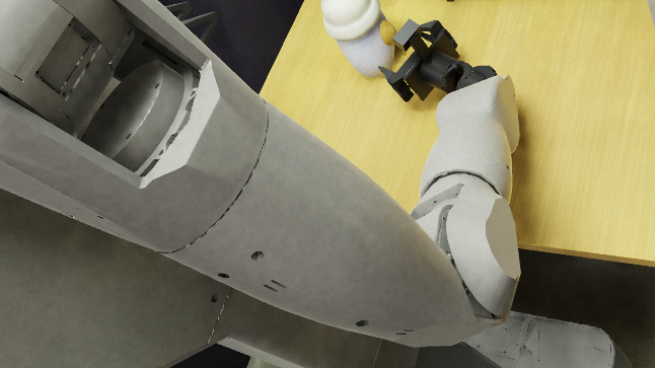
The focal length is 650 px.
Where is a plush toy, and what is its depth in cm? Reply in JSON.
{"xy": [352, 1], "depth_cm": 110.8}
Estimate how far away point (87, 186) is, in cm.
31.5
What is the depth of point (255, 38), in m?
1.911
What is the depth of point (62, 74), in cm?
30.4
